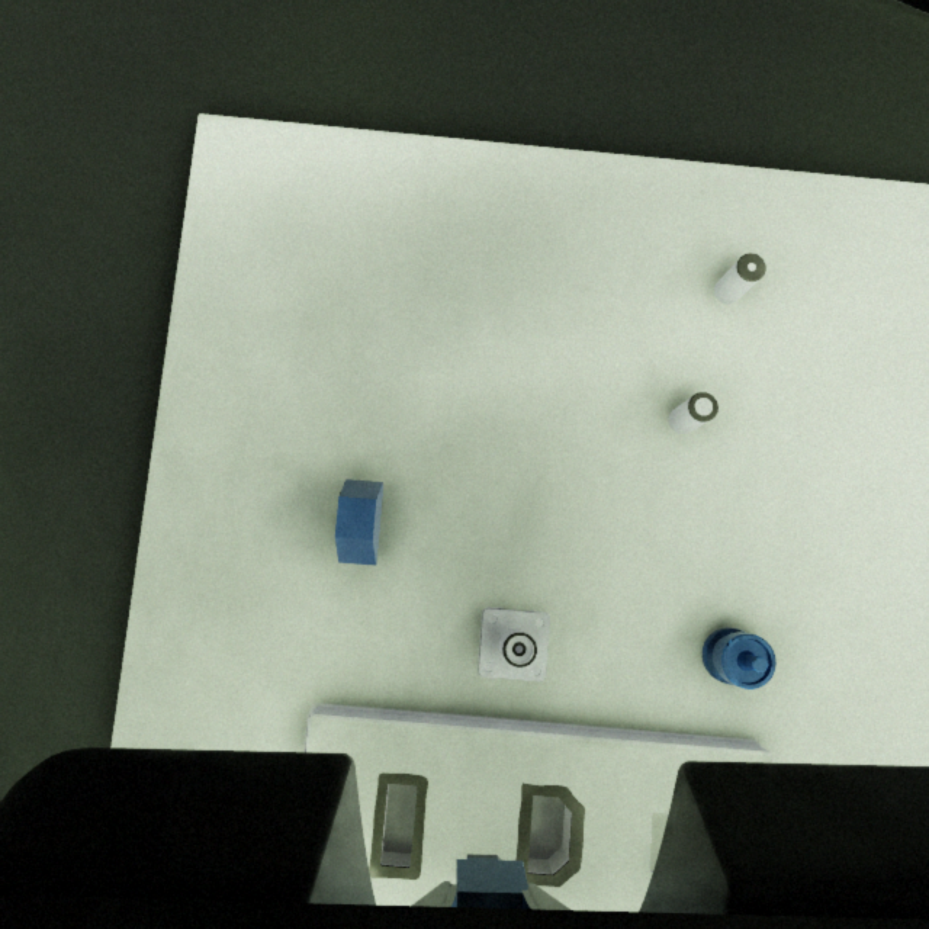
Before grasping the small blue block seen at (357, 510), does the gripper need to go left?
yep
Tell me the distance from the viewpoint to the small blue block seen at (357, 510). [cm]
19.6
